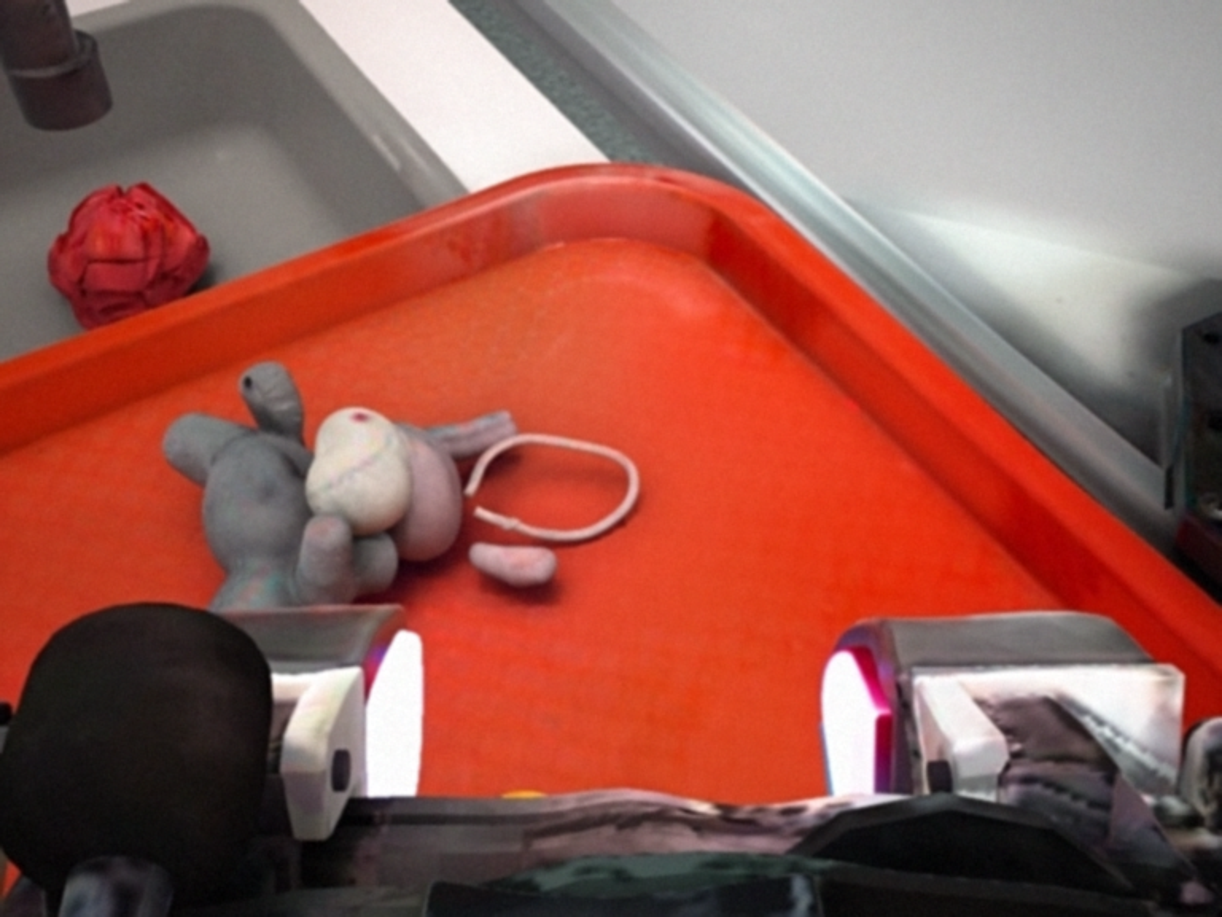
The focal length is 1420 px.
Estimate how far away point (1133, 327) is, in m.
0.37
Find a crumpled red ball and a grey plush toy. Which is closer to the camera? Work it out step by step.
Crumpled red ball: pixel (126, 276), depth ≈ 45.6 cm
Grey plush toy: pixel (385, 479), depth ≈ 29.1 cm
Compare the depths: 29.1 < 45.6
Closer to the camera: grey plush toy
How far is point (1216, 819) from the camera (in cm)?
13.1
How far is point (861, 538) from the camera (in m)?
0.33
